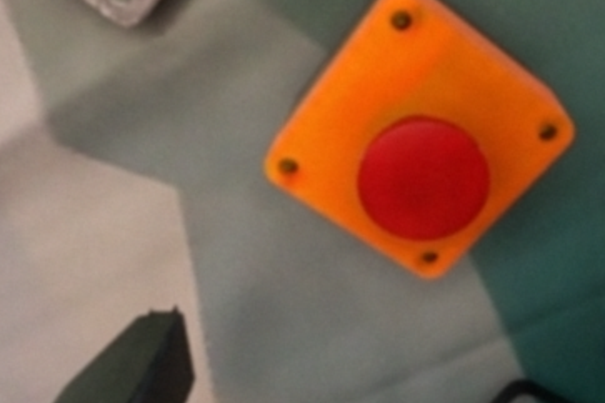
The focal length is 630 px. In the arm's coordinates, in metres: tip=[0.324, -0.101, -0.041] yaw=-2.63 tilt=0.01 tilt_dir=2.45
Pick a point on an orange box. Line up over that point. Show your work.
Orange box: pixel (402, 105)
Where the gripper would land: (411, 197)
Offset right in the image ~ -0.003 m
Offset up in the image ~ 0.020 m
Image right, in the arm's axes = (cos(yaw), sin(yaw)) = (cos(-2.63), sin(-2.63)) = (-0.872, -0.490)
Image up, in the arm's axes = (-sin(yaw), cos(yaw)) = (0.490, -0.872)
Move = offset right * image right + offset up * image up = -0.003 * (-0.872, -0.490) + 0.020 * (0.490, -0.872) = (0.012, -0.016) m
Target = tip + move = (0.324, -0.101) + (0.012, -0.016) = (0.336, -0.117) m
Distance to move = sqrt(0.012**2 + (-0.016)**2) = 0.02000 m
Lined up to begin with (within 0.02 m)? 0.02000 >= 0.02, so no
